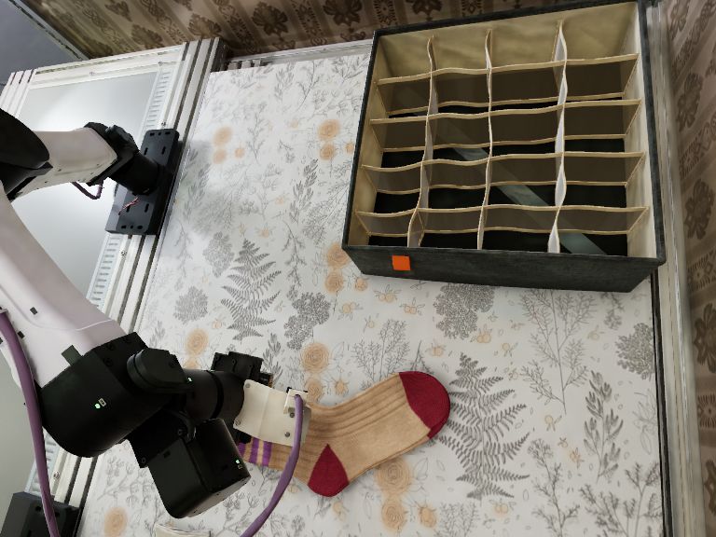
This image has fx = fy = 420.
Tell me how far into the scene the dark grey storage box at (556,163) sits, measured from the camera. Reply in plain English. It's about 486 mm away.
am i right that point (201,185) is further from camera than the striped sock at (414,406) Yes.
Depth to point (585,429), please. Reply in plain English. 454 mm or so.
